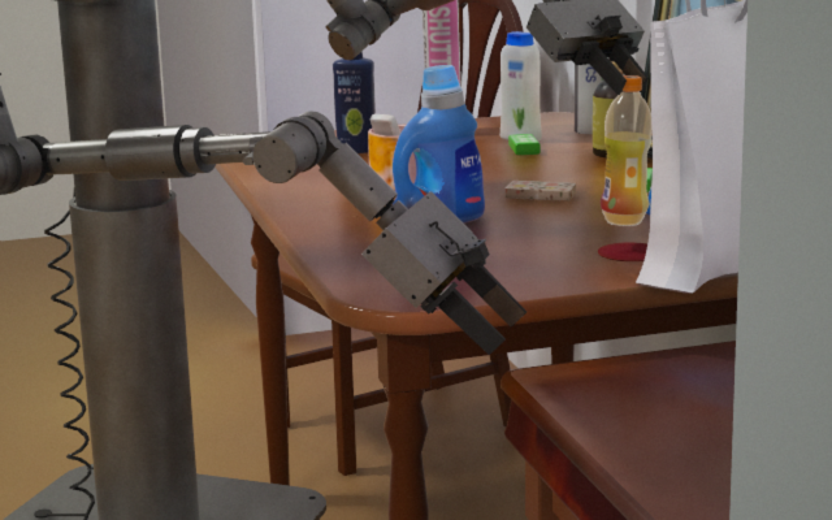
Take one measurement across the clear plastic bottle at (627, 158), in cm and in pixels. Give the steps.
Real size ~ 5.7 cm
Opposite edges: (607, 157), (647, 159)
Size in pixels = sqrt((647 - 607)**2 + (159 - 157)**2) = 40 px
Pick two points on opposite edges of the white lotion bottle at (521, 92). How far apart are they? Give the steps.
Real size ~ 7.6 cm
Opposite edges: (500, 92), (539, 92)
Size in pixels = 539 - 500 = 39 px
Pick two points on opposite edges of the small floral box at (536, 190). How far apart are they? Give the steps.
Real size ~ 11.5 cm
Opposite edges: (505, 189), (575, 192)
Size in pixels = sqrt((575 - 505)**2 + (192 - 189)**2) = 70 px
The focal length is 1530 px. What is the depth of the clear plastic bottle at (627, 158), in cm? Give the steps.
Distance from the camera = focal length * real size / size in pixels = 1530 * 5.7 / 40 = 218.0 cm
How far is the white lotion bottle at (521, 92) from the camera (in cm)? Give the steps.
Distance from the camera = focal length * real size / size in pixels = 1530 * 7.6 / 39 = 298.2 cm
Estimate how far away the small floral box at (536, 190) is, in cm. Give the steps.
Distance from the camera = focal length * real size / size in pixels = 1530 * 11.5 / 70 = 251.4 cm
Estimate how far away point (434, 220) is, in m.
1.701
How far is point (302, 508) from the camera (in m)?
2.512
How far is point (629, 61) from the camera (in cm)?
219.1
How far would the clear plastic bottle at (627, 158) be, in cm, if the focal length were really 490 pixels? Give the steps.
Distance from the camera = focal length * real size / size in pixels = 490 * 5.7 / 40 = 69.8 cm
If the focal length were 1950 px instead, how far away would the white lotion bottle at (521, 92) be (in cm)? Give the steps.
Distance from the camera = focal length * real size / size in pixels = 1950 * 7.6 / 39 = 380.0 cm
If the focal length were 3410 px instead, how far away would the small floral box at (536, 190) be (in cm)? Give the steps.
Distance from the camera = focal length * real size / size in pixels = 3410 * 11.5 / 70 = 560.2 cm
